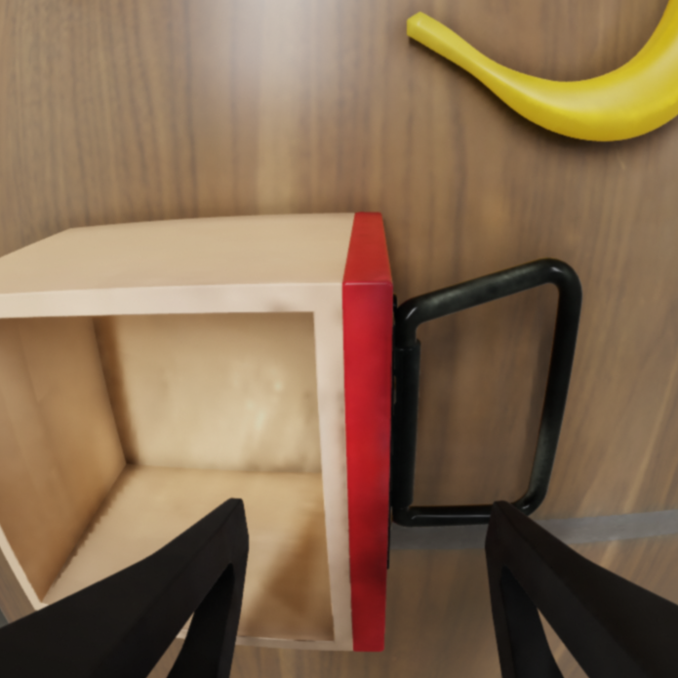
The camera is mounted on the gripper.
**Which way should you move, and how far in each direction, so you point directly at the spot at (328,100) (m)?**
Left 0.013 meters; up 0.092 meters

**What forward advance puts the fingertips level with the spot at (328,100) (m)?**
~0.094 meters

